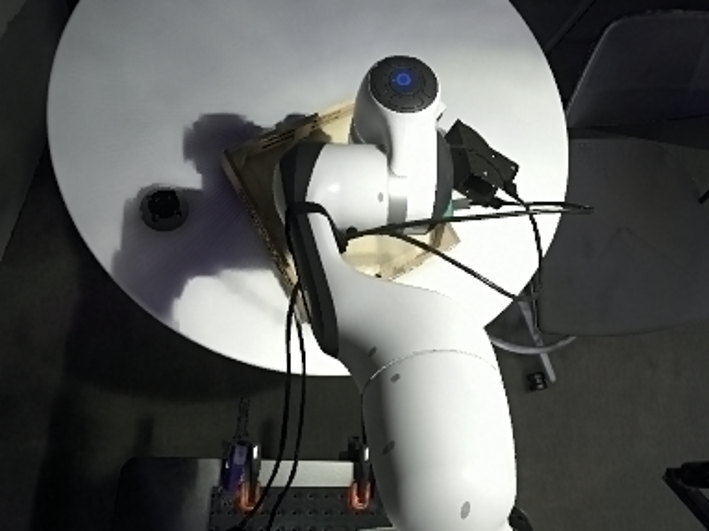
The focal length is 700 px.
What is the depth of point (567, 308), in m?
1.527
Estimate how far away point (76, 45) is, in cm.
114.2
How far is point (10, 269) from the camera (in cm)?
201.4
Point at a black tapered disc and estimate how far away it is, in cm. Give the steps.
Pixel: (176, 200)
Opposite edges: (139, 209), (188, 209)
Apparent size = 188 - 139 = 49 px
Physical size: about 7.3 cm
Depth = focal length * physical size / apparent size = 700 * 7.3 / 49 = 104.3 cm
